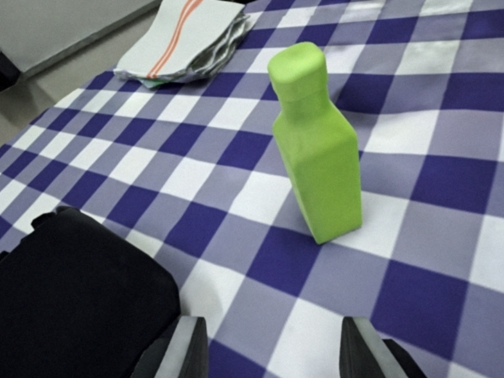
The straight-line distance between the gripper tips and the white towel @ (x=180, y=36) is 41 cm.
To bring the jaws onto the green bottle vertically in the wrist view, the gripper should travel 7 cm up.
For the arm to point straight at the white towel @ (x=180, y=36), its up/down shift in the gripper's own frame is 19 cm up.
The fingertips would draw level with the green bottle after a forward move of 5 cm.
